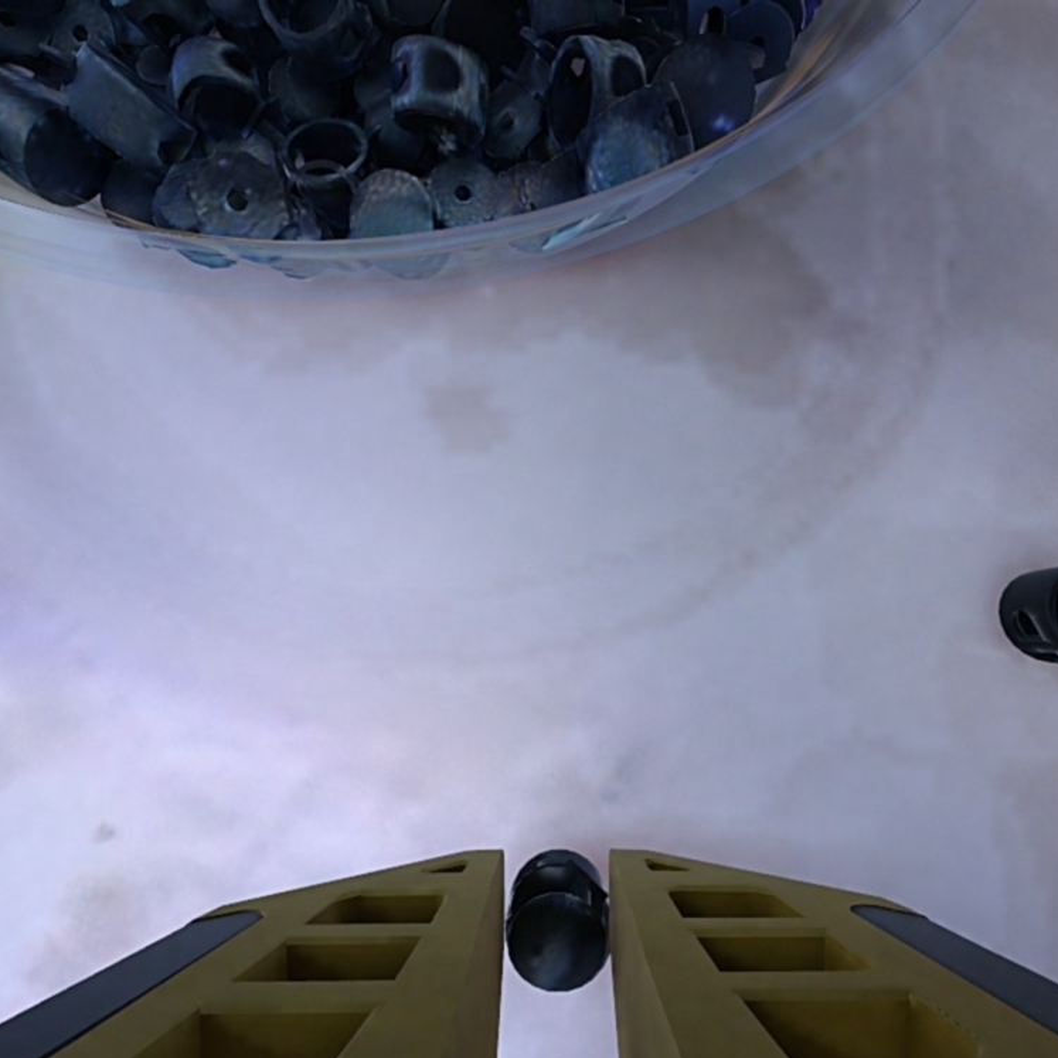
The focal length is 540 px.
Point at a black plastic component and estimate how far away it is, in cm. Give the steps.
Pixel: (547, 941)
Endpoints: (508, 923), (604, 925)
Apparent size = √((604 - 508)² + (925 - 923)²) = 96 px
Actual size ≈ 1.3 cm
Depth = focal length · actual size / apparent size = 540 · 1.3 / 96 = 7.3 cm
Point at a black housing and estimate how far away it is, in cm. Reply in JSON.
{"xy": [1051, 616], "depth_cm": 8.8}
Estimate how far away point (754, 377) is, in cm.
10.9
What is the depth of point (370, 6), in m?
0.10
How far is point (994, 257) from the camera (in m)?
0.11
